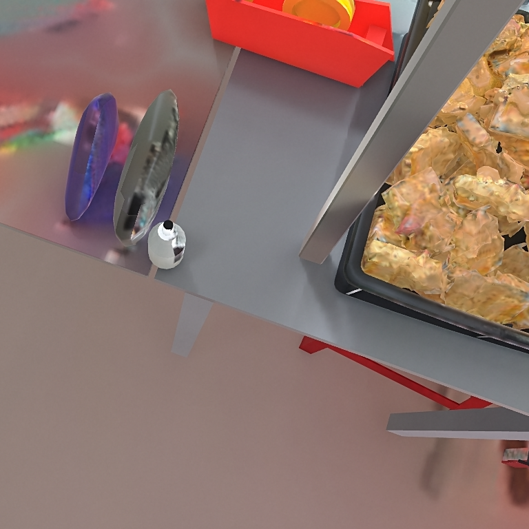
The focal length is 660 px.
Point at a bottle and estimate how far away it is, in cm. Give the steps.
Location: (164, 253)
Edge pixels: (148, 244), (184, 246)
Apparent size = √((184 - 148)² + (246 - 244)²) = 36 px
Real size ≈ 4.4 cm
Depth = focal length · real size / apparent size = 660 · 4.4 / 36 = 80.7 cm
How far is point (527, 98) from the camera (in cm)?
76.5
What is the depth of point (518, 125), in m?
0.773
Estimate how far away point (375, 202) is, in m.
0.788
